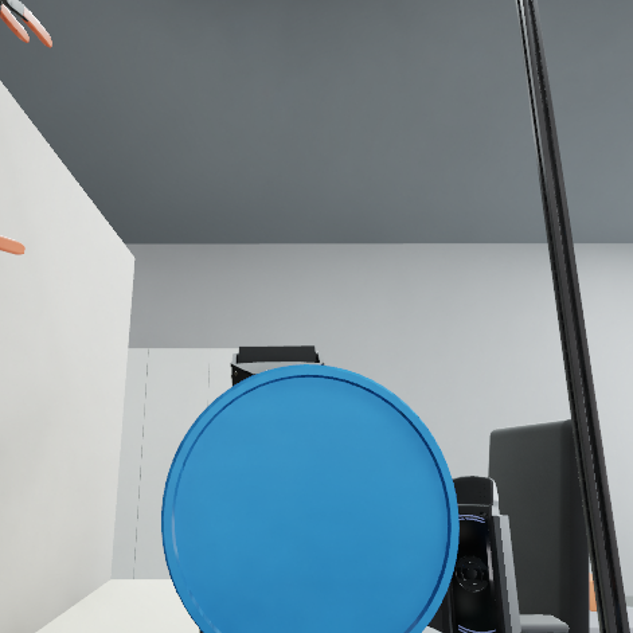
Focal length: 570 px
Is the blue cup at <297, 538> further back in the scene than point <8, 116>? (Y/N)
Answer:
N.
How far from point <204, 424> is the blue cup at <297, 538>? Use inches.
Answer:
1.1 inches.
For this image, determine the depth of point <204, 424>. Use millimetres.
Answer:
110 millimetres.
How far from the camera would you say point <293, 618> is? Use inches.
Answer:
4.1 inches.
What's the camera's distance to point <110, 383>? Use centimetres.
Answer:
149.8 centimetres.
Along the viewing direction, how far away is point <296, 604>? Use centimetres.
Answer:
10.5 centimetres.
